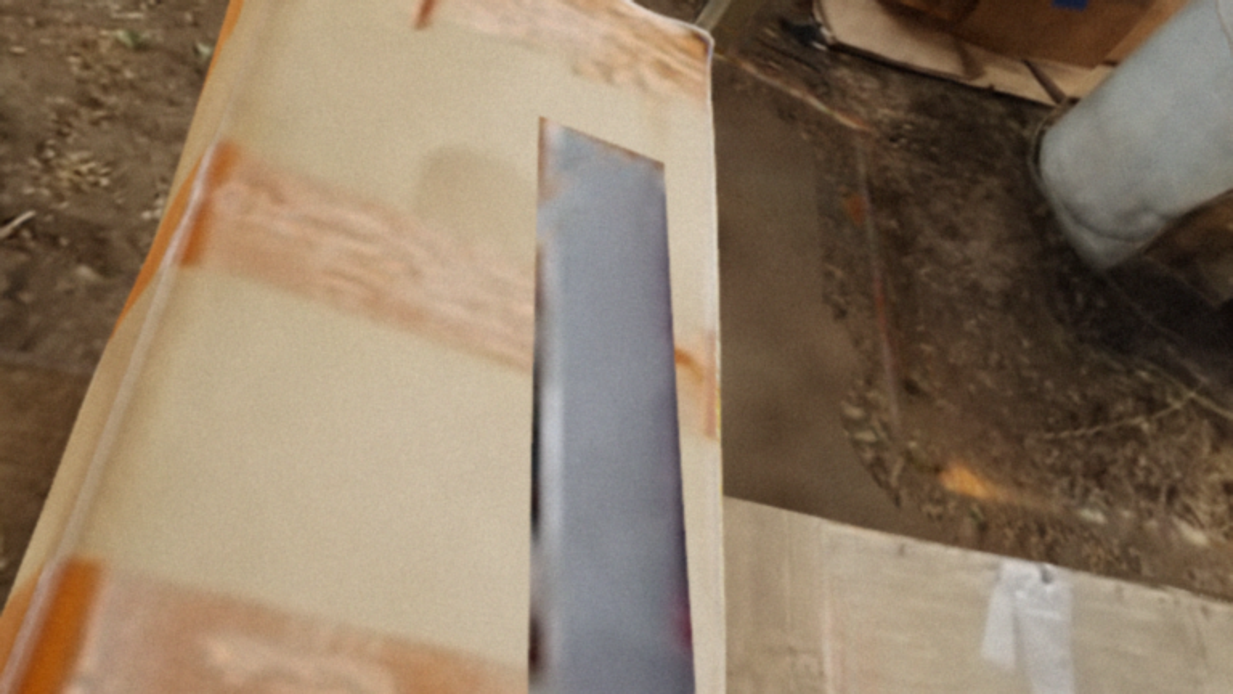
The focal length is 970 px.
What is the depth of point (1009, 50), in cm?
126.2
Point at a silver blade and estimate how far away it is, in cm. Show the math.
Location: (620, 482)
Opposite edges: (533, 404), (677, 404)
Size in pixels = 677 - 533 = 144 px
Physical size ≈ 1.8 cm
Depth = focal length · physical size / size in pixels = 970 · 1.8 / 144 = 12.1 cm
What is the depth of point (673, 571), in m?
0.11
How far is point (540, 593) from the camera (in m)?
0.11
